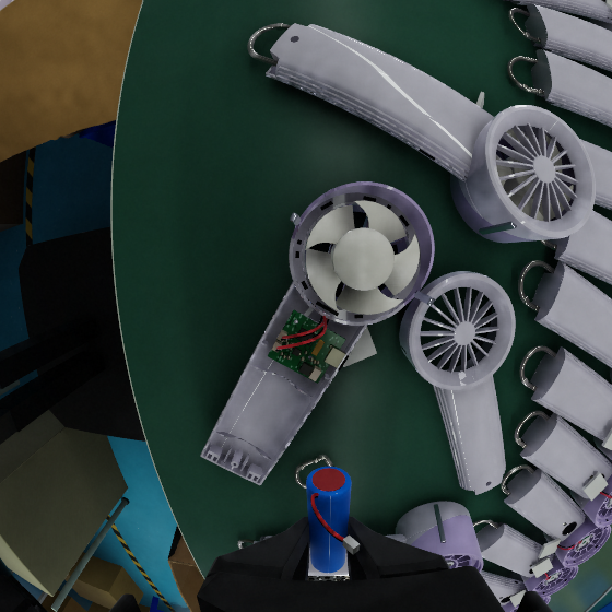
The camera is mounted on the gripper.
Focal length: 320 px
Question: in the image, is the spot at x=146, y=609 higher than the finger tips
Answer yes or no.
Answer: no

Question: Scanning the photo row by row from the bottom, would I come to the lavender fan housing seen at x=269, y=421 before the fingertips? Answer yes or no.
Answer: no

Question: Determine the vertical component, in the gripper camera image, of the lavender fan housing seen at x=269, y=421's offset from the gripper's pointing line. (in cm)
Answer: 4.5cm up

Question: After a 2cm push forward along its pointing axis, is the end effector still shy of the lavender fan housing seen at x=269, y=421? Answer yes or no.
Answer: yes

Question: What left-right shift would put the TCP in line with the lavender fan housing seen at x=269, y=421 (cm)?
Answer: 3.3cm to the left

